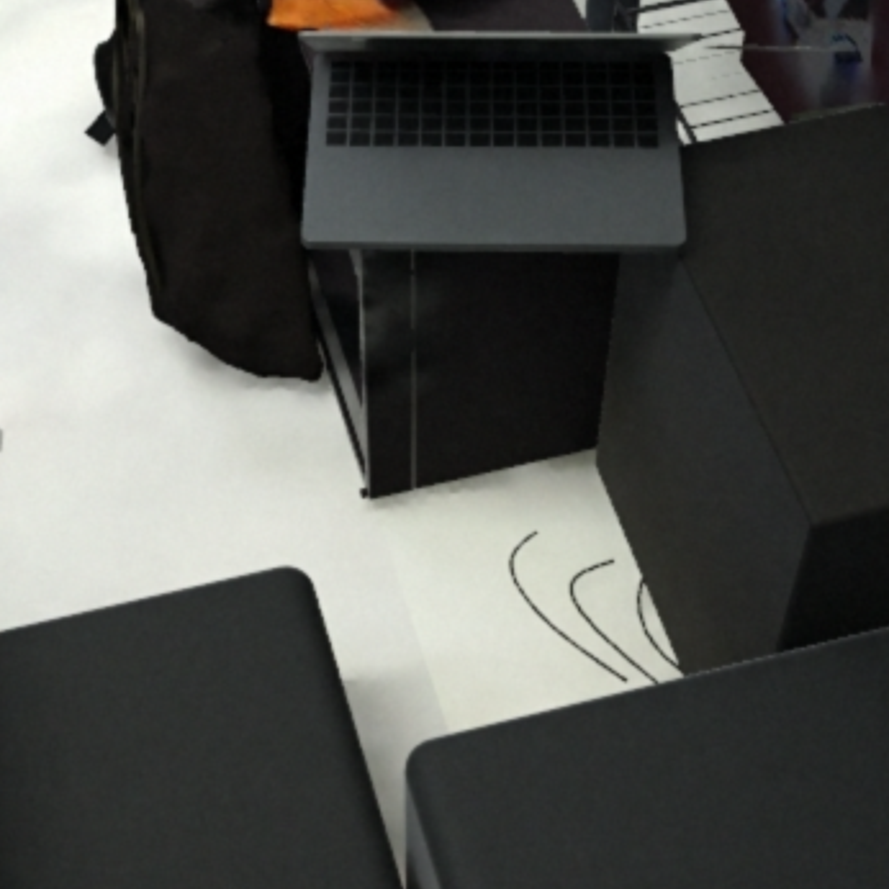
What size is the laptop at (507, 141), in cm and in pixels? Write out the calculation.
Physical size ≈ 30.4 cm
Edges: (308, 139), (677, 143)
Size in pixels = √((677 - 308)² + (143 - 139)²) = 369 px
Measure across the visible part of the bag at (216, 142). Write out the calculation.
Physical size ≈ 17.1 cm
Edges: (118, 161), (282, 131)
Size in pixels = √((282 - 118)² + (161 - 131)²) = 167 px
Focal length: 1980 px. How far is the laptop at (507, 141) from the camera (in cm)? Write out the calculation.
Distance = focal length · physical size / size in pixels = 1980 · 30.4 / 369 = 163.1 cm
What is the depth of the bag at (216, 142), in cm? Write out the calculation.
Distance = focal length · physical size / size in pixels = 1980 · 17.1 / 167 = 202.7 cm
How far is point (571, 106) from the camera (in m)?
1.651
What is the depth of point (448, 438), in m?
1.899
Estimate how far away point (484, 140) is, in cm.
163.2
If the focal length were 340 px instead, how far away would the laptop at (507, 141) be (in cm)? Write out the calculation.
Distance = focal length · physical size / size in pixels = 340 · 30.4 / 369 = 28.0 cm
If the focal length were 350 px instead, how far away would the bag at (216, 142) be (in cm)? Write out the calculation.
Distance = focal length · physical size / size in pixels = 350 · 17.1 / 167 = 35.8 cm
